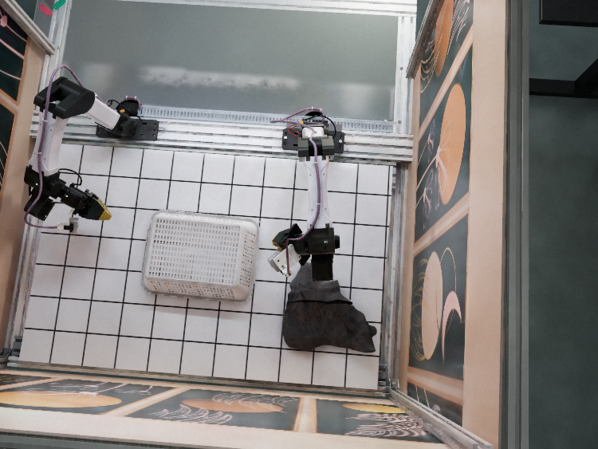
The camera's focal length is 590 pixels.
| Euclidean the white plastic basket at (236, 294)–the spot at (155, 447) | 0.93 metres |
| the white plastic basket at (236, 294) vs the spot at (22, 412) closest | the spot at (22, 412) |
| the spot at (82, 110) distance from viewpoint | 1.54 metres |
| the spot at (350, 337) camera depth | 1.73 metres |
